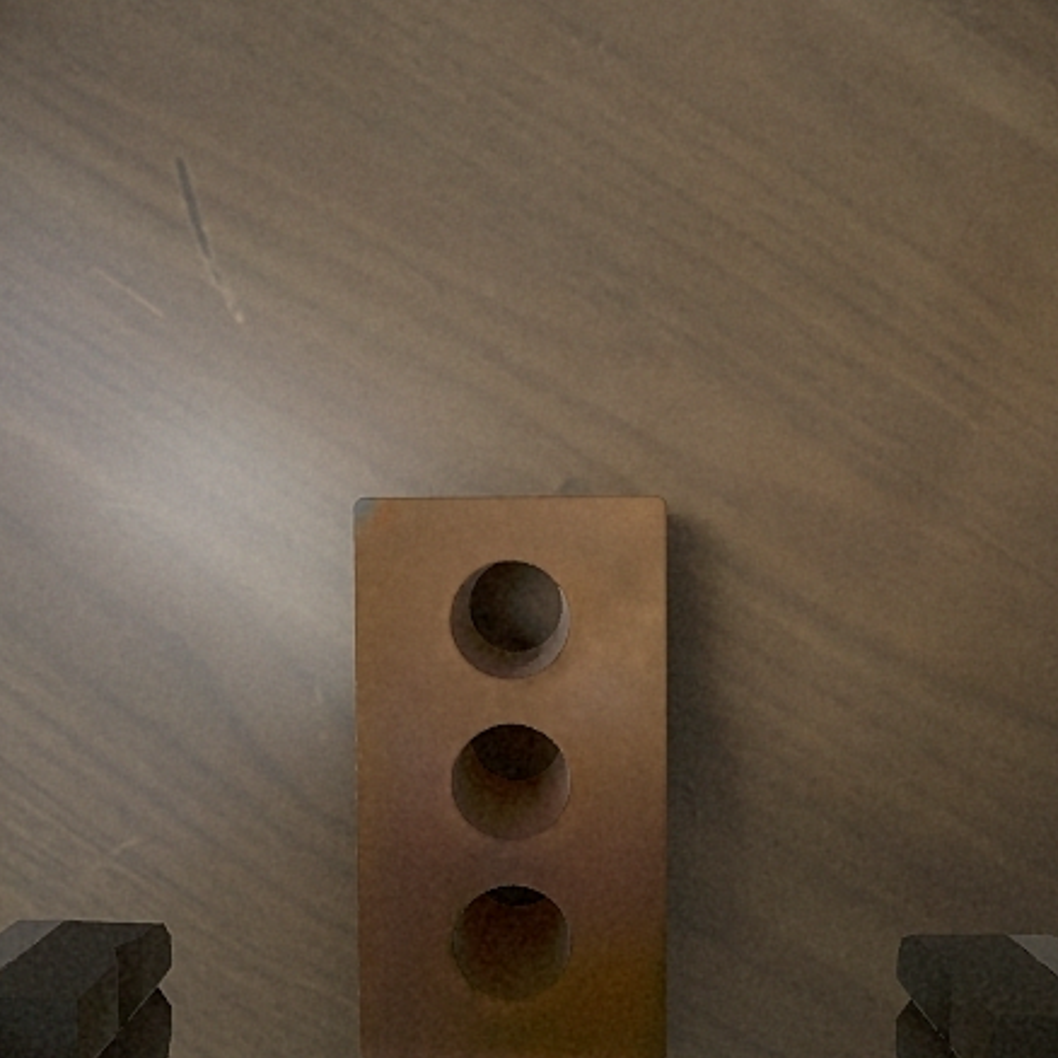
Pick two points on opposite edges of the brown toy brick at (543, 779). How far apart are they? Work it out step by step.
True span ≈ 5.4 cm
Edges: (357, 779), (666, 779)
Span in the image = 666 − 357 = 309 px
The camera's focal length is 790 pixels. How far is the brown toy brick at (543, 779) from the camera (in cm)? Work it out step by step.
Depth = focal length × true span / span in the image = 790 × 5.4 / 309 = 13.8 cm
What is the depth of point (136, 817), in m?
0.178
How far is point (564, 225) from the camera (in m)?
0.174
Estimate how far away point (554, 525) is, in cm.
13.7
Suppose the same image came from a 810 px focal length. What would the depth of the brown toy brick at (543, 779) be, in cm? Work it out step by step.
Depth = focal length × true span / span in the image = 810 × 5.4 / 309 = 14.2 cm
